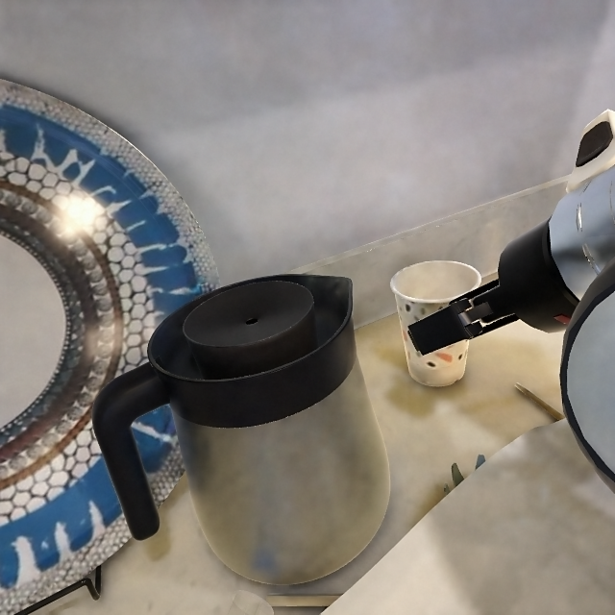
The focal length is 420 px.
What's the distance to the surface at [145, 13] from the camera position, in cm?
The surface at [145, 13] sits about 38.0 cm away.

How far is the surface at [362, 400] from where the picture was taken, in cm?
Estimated at 27.8 cm.

Need depth of the steel carafe at [282, 434] from the camera. (Unit: cm)
Depth: 23.7 cm.

Tell me which of the plate stand at [70, 589] and the surface at [319, 360] is more distant from the lens.
The plate stand at [70, 589] is the farther one.

Looking at this photo, what's the depth of the surface at [451, 36], in cm?
It's roughly 51.0 cm from the lens.

I'm wondering how far the surface at [451, 36] is from the plate stand at [70, 589]. (Unit: cm)
My estimate is 65.5 cm.

For the surface at [158, 177] and the surface at [505, 470], which is farther from the camera?
My answer is the surface at [158, 177].

